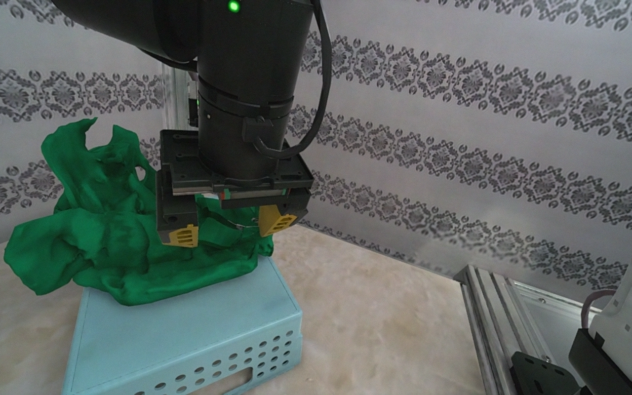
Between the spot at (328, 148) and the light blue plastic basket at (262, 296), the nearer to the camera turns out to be the light blue plastic basket at (262, 296).
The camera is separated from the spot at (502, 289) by 50.1cm.
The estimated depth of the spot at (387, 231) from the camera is 58.8cm.
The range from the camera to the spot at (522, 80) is 41.1cm.
